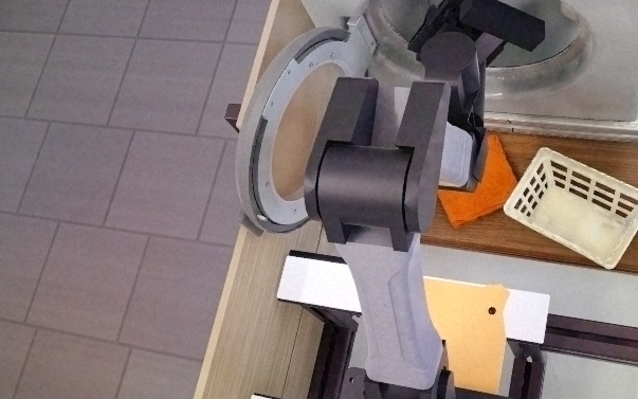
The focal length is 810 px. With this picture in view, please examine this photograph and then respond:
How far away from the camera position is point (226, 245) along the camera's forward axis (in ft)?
7.11

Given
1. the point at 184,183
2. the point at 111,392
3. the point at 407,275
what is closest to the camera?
the point at 407,275

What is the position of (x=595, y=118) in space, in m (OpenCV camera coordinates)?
(0.351, -0.104, 1.025)

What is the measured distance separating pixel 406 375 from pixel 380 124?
0.783 feet

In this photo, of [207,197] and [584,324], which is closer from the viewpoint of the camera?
[584,324]

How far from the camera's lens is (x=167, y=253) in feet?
7.27

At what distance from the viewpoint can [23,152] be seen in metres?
2.50

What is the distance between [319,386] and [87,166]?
1.47 metres

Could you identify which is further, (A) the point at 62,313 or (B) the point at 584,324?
(A) the point at 62,313

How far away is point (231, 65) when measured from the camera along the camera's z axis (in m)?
2.38

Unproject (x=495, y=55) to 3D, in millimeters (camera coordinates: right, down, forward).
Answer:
(204, -166, 931)

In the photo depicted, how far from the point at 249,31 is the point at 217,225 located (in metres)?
0.61

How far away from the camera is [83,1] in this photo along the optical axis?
2.65 m

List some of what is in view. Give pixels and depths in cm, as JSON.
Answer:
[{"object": "cream plastic basket", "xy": [607, 228], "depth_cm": 101.2}]

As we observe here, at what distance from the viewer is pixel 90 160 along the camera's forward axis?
240.8 centimetres

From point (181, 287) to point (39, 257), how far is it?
471mm

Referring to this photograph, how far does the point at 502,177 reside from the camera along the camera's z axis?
1.07 meters

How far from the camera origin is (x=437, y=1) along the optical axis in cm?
104.8
